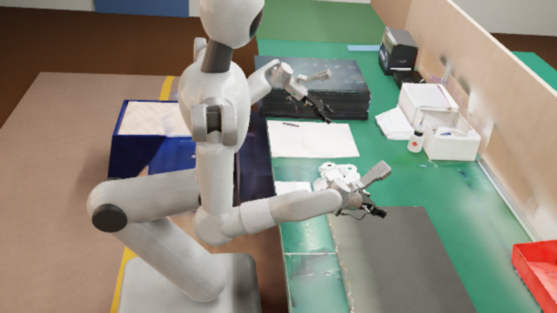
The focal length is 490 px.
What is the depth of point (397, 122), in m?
2.327
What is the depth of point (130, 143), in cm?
265.4
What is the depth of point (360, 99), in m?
2.283
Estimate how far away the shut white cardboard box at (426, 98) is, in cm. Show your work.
True size ≈ 24.0 cm
Edge pixels: (400, 109), (446, 90)
Size in the image = √((446 − 400)² + (109 − 90)²) = 50 px
Distance = focal length × true size / size in the image = 490 × 24.0 / 50 = 235.2 cm
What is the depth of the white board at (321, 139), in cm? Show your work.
True size ≈ 37.4 cm
Edge pixels: (269, 139), (353, 139)
Size in the image = 353 − 269 = 84 px
Distance = focal length × true size / size in the image = 490 × 37.4 / 84 = 218.2 cm
